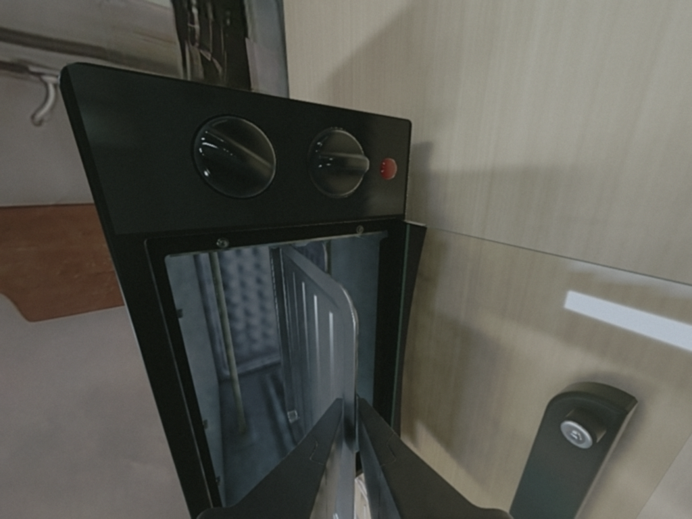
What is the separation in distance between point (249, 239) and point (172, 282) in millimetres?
51

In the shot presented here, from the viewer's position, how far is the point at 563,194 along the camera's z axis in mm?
117

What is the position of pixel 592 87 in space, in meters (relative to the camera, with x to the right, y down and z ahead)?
(0.107, -0.075, 0.103)

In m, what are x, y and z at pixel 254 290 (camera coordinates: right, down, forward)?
(-0.128, 0.044, 0.333)

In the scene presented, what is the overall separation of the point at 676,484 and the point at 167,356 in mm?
239

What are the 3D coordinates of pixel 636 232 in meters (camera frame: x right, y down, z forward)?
(0.121, -0.011, 0.099)

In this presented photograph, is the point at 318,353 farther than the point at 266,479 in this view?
Yes

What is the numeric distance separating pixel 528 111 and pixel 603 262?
3.27 inches

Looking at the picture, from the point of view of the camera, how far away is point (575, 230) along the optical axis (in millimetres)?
115

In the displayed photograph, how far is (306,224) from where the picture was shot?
5.72 inches

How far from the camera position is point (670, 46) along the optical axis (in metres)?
0.085

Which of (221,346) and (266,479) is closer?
(266,479)

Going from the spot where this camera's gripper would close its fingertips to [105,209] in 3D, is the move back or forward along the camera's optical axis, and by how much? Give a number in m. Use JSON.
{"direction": "back", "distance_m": 0.027}

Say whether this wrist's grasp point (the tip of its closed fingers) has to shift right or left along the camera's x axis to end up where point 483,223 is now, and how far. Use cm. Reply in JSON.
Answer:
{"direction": "right", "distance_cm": 8.5}

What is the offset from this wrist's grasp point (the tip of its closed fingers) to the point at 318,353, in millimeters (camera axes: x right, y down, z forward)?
(-21, -16, 28)

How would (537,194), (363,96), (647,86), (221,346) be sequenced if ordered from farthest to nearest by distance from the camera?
(221,346)
(363,96)
(537,194)
(647,86)

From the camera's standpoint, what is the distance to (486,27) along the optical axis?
13.5 cm

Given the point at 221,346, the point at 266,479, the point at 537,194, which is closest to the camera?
the point at 266,479

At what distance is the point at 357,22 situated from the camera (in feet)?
0.750

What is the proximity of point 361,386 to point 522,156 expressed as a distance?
269 millimetres

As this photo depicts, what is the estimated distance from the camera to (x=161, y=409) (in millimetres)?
132

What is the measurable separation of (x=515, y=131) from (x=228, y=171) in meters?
0.152

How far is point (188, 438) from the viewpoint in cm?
14.3

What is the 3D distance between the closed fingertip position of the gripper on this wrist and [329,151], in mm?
138

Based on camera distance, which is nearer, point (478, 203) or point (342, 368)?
point (342, 368)

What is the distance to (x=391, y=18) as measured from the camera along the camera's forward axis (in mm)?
192

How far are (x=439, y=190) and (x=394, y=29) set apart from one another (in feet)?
0.453
